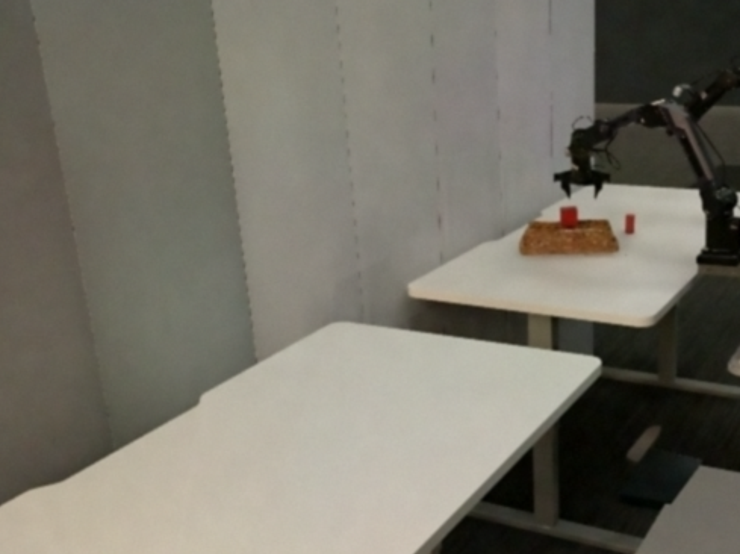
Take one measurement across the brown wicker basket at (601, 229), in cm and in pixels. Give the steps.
Physical size ≈ 27.6 cm
Edges: (520, 238), (614, 235)
Apparent size = sqrt((614 - 520)^2 + (238 - 235)^2) = 94 px
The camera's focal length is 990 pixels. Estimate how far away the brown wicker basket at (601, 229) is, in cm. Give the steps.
Distance from the camera = focal length * physical size / apparent size = 990 * 27.6 / 94 = 290.7 cm
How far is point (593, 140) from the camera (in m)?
2.71
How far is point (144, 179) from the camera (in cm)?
184.6
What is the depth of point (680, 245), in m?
2.95
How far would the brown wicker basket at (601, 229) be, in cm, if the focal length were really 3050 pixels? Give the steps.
Distance from the camera = focal length * physical size / apparent size = 3050 * 27.6 / 94 = 895.5 cm
